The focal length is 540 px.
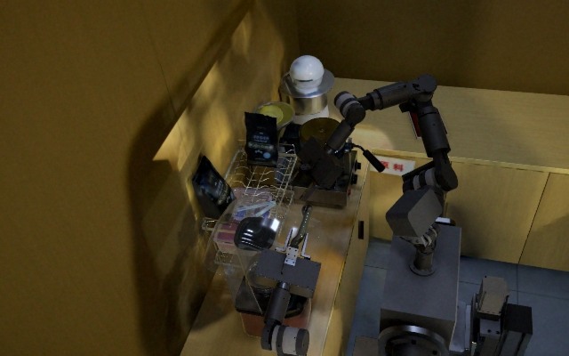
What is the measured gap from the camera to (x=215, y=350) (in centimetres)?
182.2

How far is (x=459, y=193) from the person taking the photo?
2506 mm

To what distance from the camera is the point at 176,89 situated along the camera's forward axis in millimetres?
1561

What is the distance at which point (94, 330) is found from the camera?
1309 millimetres

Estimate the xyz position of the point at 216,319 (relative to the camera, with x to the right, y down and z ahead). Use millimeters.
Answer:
(-239, 499, 1905)

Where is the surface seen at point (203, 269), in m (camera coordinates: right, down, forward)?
(-0.289, 0.324, 1.926)

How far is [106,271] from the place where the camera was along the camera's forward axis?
1.325 m

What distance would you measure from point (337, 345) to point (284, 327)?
100.6cm

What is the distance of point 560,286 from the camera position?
265.8 cm

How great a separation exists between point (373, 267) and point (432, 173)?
1296 millimetres

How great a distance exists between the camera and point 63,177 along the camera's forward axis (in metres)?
1.127

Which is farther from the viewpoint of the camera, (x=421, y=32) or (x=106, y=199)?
(x=421, y=32)

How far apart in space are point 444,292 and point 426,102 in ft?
2.208

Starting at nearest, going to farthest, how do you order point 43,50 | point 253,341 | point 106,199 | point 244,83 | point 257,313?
point 43,50
point 106,199
point 257,313
point 253,341
point 244,83

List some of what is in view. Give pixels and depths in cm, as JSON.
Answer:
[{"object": "black coffee bag", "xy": [255, 151], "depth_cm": 197.9}, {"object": "wooden cupboard", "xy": [351, 279], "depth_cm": 233.0}]

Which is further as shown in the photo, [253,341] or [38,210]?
[253,341]

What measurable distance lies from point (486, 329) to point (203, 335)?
3.109ft

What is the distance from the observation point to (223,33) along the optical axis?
1840 mm
